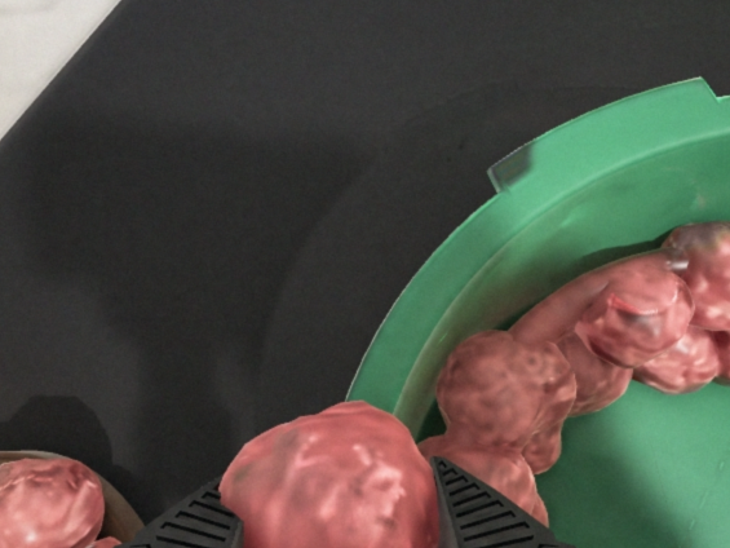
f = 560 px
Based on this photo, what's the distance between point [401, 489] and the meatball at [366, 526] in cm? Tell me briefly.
Best guess: 1.4 centimeters.
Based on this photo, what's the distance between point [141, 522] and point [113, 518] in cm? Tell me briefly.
Best guess: 2.7 centimeters.
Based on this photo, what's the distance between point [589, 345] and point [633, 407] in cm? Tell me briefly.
Best guess: 8.3 centimeters.
